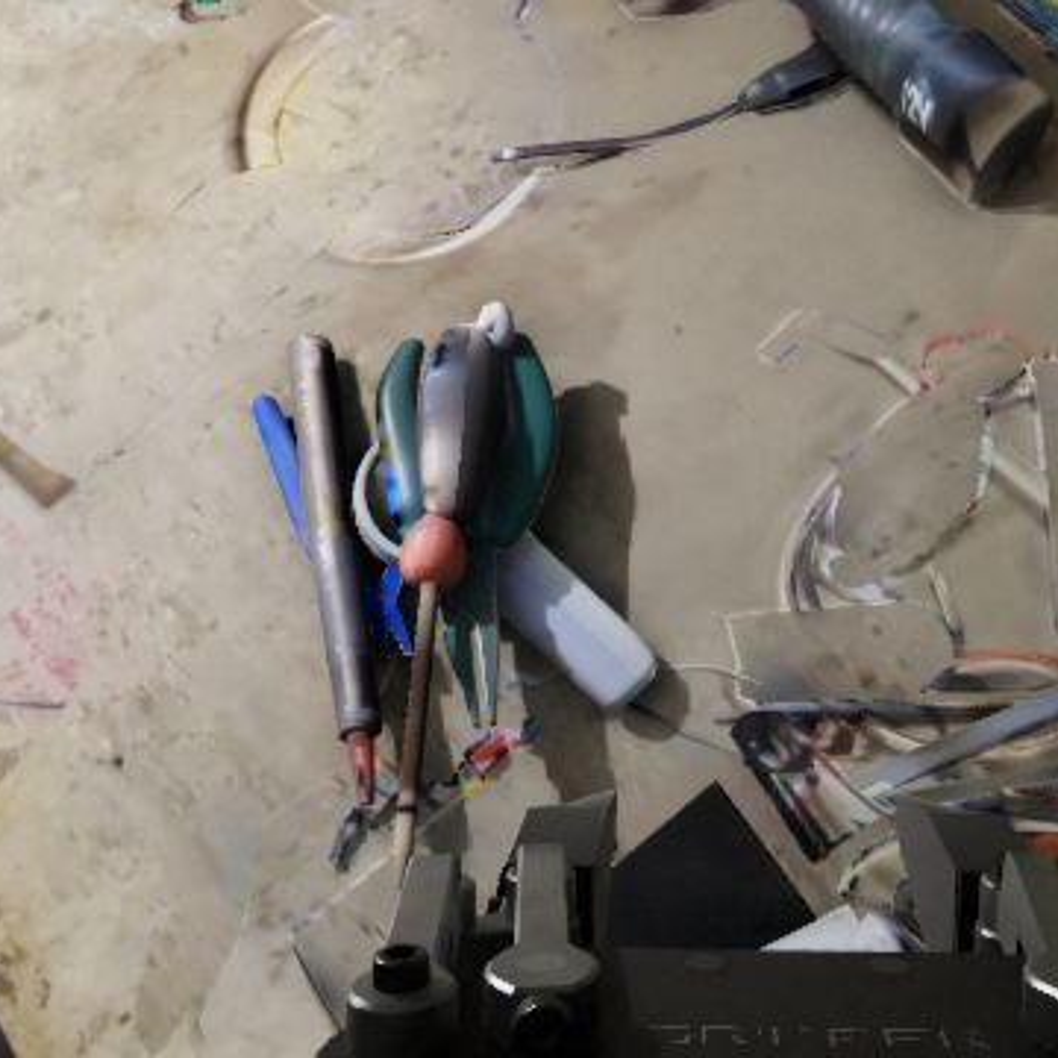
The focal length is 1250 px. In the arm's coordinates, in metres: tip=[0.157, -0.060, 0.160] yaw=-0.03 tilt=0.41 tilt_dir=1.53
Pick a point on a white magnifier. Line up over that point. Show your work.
White magnifier: at (556, 603)
Where the gripper would land: (730, 851)
Offset right in the image ≈ -0.060 m
Offset up in the image ≈ 0.096 m
Image right, in the arm's axes = (cos(yaw), sin(yaw)) = (cos(-0.03), sin(-0.03)) = (1.000, -0.030)
Image up, in the arm's axes = (-sin(yaw), cos(yaw)) = (0.030, 1.000)
Move = offset right × image right + offset up × image up = -0.060 × (1.000, -0.030) + 0.096 × (0.030, 1.000) = (-0.057, 0.098) m
New position = tip + move = (0.157, -0.060) + (-0.057, 0.098) = (0.100, 0.038) m
Length of the move = √((-0.057)² + 0.098²) = 0.113 m
Lined up before the move (within 0.02 m)? 0.113 ≥ 0.02, so no
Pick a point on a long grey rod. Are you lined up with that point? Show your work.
Long grey rod: at (327, 545)
Where the gripper would land: (730, 851)
Offset right in the image ≈ -0.143 m
Offset up in the image ≈ 0.114 m
Image right, in the arm's axes = (cos(yaw), sin(yaw)) = (cos(-0.03), sin(-0.03)) = (1.000, -0.030)
Image up, in the arm's axes = (-sin(yaw), cos(yaw)) = (0.030, 1.000)
Move = offset right × image right + offset up × image up = -0.143 × (1.000, -0.030) + 0.114 × (0.030, 1.000) = (-0.140, 0.118) m
New position = tip + move = (0.157, -0.060) + (-0.140, 0.118) = (0.017, 0.058) m
Length of the move = √((-0.140)² + 0.118²) = 0.183 m
Lined up (within 0.02 m)? 0.183 ≥ 0.02, so no
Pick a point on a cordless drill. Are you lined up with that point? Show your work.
Cordless drill: at (977, 113)
Where the gripper would land: (730, 851)
Offset right in the image ≈ 0.101 m
Offset up in the image ≈ 0.298 m
Image right, in the arm's axes = (cos(yaw), sin(yaw)) = (cos(-0.03), sin(-0.03)) = (1.000, -0.030)
Image up, in the arm's axes = (-sin(yaw), cos(yaw)) = (0.030, 1.000)
Move = offset right × image right + offset up × image up = 0.101 × (1.000, -0.030) + 0.298 × (0.030, 1.000) = (0.110, 0.295) m
New position = tip + move = (0.157, -0.060) + (0.110, 0.295) = (0.267, 0.235) m
Length of the move = √(0.110² + 0.295²) = 0.315 m
Lined up (within 0.02 m)? 0.315 ≥ 0.02, so no
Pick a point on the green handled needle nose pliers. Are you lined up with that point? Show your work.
Green handled needle nose pliers: at (536, 415)
Where the gripper would land: (730, 851)
Offset right in the image ≈ -0.070 m
Offset up in the image ≈ 0.166 m
Image right, in the arm's axes = (cos(yaw), sin(yaw)) = (cos(-0.03), sin(-0.03)) = (1.000, -0.030)
Image up, in the arm's axes = (-sin(yaw), cos(yaw)) = (0.030, 1.000)
Move = offset right × image right + offset up × image up = -0.070 × (1.000, -0.030) + 0.166 × (0.030, 1.000) = (-0.065, 0.168) m
New position = tip + move = (0.157, -0.060) + (-0.065, 0.168) = (0.092, 0.108) m
Length of the move = √((-0.065)² + 0.168²) = 0.180 m
Lined up (within 0.02 m)? 0.180 ≥ 0.02, so no
